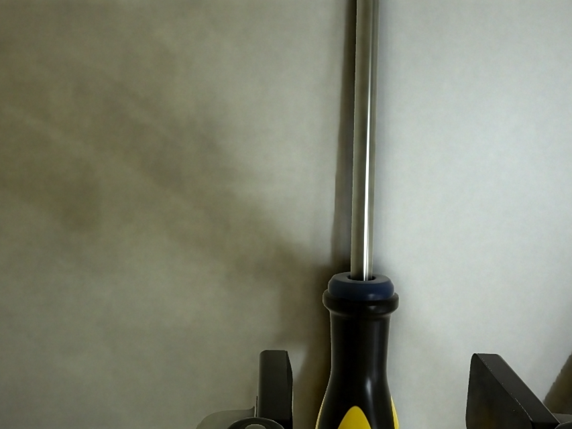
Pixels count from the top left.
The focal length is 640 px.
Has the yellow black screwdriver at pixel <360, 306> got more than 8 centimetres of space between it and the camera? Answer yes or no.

yes

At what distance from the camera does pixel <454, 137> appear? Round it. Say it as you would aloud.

twenty centimetres

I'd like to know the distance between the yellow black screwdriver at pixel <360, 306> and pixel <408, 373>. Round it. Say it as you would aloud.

four centimetres

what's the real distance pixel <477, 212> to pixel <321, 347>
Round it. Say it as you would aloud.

seven centimetres

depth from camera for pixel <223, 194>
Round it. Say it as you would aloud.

twenty centimetres

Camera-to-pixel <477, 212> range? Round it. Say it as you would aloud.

twenty-one centimetres

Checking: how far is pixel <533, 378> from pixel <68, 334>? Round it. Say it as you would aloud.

sixteen centimetres

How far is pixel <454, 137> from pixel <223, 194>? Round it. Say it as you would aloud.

seven centimetres

